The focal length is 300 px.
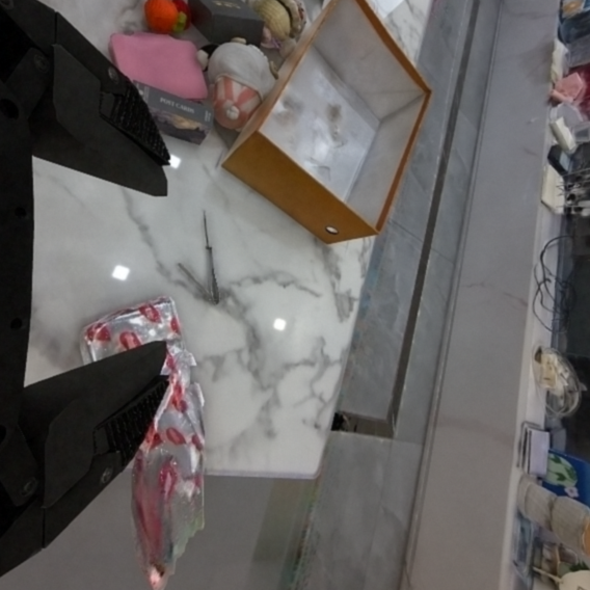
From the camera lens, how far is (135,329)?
325 mm

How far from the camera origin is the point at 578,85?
1.240 meters

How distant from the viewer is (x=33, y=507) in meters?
0.092

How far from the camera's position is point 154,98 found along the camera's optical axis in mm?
295

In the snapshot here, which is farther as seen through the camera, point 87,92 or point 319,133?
point 319,133

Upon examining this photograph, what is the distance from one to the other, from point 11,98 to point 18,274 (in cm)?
3.8

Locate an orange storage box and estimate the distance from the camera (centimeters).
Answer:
(352, 135), 51.5 centimeters

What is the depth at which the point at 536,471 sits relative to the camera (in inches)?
43.97

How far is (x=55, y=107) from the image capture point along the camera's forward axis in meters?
0.082

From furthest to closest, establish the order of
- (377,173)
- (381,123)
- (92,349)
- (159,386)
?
(381,123) → (377,173) → (92,349) → (159,386)

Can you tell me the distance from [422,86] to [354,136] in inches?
5.16

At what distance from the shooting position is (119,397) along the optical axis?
0.418ft

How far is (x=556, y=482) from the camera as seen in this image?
1.138 m

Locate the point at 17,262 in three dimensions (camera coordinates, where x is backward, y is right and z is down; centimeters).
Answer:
(-6.5, -6.0, -0.8)

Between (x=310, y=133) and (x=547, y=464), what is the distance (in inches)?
55.32

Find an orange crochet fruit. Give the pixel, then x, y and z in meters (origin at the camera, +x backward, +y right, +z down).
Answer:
(163, 22), at (-0.319, -0.159, -0.332)

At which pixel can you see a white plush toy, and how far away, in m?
(250, 73), 0.346 m

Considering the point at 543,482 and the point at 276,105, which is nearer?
the point at 276,105

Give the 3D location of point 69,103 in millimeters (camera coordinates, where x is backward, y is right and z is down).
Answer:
(-86, -70, -61)

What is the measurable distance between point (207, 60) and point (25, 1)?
0.352 m
